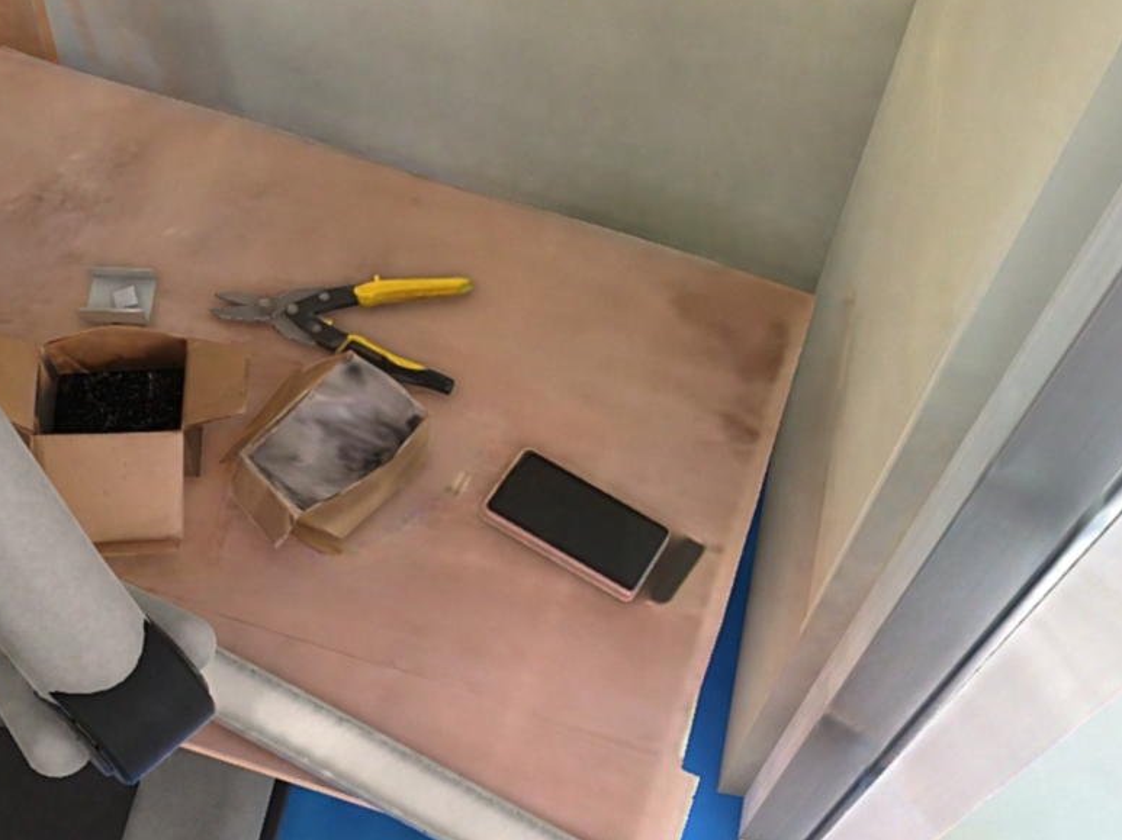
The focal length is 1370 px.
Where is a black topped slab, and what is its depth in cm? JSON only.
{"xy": [610, 538], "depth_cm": 122.7}
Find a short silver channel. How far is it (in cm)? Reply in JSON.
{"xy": [103, 295], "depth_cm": 128.6}
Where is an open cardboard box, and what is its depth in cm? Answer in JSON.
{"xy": [142, 479], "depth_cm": 113.2}
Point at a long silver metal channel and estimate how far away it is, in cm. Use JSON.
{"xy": [340, 740], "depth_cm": 111.6}
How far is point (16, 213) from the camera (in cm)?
131.7
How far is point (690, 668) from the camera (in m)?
1.206
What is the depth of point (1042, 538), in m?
0.956
